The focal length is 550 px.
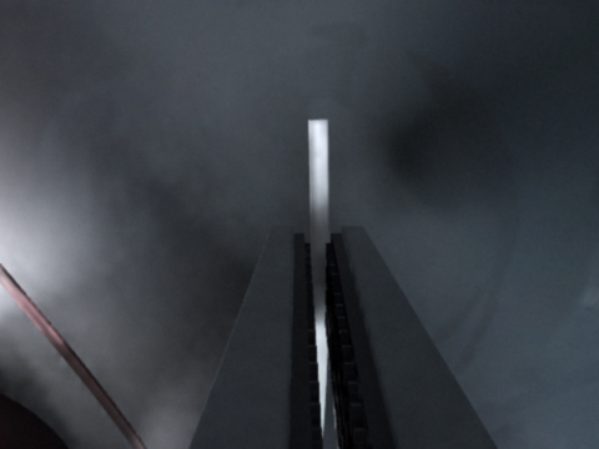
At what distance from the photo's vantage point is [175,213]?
13.9 centimetres

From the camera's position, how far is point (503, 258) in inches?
5.62

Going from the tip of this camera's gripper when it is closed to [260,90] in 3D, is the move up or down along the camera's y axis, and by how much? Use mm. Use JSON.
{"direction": "up", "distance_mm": 43}

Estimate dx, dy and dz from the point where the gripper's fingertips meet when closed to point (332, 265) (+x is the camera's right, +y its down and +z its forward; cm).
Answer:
(0.2, -0.5, -1.4)

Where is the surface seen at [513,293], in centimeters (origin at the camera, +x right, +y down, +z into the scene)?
(5.6, 1.8, 14.6)

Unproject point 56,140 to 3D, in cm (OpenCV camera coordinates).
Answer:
(-5.8, -2.0, 13.3)

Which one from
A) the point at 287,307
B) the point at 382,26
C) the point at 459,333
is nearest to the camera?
the point at 287,307

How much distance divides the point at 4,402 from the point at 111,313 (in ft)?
0.126

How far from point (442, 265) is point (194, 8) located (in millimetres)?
87

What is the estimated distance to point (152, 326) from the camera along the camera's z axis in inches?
5.85

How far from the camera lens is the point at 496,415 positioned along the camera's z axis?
157 mm

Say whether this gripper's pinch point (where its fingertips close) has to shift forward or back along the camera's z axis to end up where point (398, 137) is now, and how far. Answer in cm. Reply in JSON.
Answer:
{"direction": "forward", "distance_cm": 2.6}

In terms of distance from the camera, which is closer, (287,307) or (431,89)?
(287,307)

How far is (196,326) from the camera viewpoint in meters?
0.149

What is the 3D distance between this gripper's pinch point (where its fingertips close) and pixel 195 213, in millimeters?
46

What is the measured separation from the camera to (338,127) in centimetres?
13.2

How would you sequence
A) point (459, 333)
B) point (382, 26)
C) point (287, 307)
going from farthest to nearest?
point (459, 333) → point (382, 26) → point (287, 307)

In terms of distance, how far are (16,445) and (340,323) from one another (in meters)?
0.114

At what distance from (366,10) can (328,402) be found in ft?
0.339

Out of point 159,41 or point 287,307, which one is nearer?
point 287,307

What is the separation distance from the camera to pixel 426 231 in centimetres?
14.0

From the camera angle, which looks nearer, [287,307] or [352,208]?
[287,307]

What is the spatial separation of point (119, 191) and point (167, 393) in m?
0.059

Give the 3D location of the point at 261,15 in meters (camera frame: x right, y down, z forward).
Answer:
(-0.009, -0.047, 0.125)

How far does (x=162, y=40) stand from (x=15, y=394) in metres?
0.106

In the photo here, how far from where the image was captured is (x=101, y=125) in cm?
13.2

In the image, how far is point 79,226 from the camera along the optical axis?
5.51 inches
